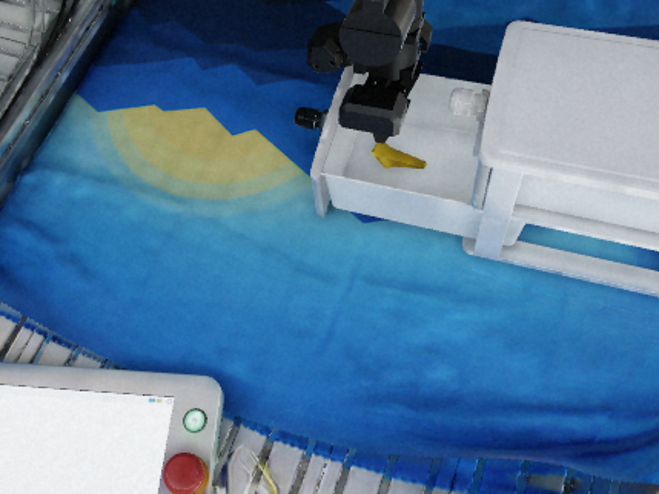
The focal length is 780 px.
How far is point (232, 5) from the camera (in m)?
1.11
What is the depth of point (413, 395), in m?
0.79
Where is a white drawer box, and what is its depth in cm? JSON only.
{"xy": [570, 102], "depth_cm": 71.6}
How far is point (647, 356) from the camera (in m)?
0.78
